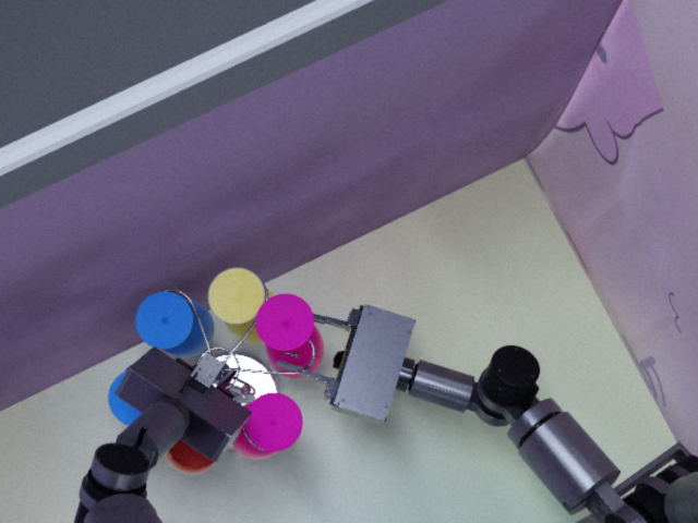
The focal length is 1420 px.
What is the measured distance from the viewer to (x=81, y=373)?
7.080 ft

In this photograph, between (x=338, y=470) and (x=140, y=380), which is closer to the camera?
(x=140, y=380)

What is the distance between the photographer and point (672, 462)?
7.111ft

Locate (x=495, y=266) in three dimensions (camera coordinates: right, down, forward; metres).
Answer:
(0.229, 0.008, 2.220)

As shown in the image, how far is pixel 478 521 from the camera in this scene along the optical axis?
213.7 cm

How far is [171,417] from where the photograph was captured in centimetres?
162.9

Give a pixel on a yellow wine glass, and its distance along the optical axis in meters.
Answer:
(230,286), 1.868 meters

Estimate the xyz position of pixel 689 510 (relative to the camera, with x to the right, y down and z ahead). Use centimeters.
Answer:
(40.6, 29.7, 169.3)

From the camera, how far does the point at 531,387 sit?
72.74 inches

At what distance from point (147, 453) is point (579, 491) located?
1.858 feet

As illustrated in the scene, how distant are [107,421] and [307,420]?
11.81 inches

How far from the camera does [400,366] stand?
1.918m

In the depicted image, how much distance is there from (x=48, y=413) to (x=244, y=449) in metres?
0.370

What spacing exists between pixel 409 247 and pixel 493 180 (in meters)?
0.174

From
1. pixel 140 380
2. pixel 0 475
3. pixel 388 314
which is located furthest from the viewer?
pixel 0 475

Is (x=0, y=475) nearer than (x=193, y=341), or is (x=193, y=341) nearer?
(x=193, y=341)

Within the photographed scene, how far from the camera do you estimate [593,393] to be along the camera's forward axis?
2184mm

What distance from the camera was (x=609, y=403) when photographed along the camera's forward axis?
7.159 ft
